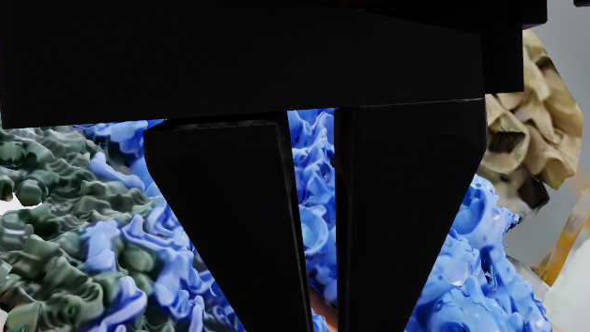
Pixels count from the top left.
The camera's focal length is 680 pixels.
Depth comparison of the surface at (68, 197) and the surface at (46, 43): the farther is the surface at (68, 197).
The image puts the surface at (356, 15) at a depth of 0.099 meters.
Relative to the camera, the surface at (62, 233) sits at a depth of 0.369 meters.
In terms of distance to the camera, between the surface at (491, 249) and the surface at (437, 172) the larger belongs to the surface at (491, 249).
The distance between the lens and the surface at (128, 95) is 0.098 meters.
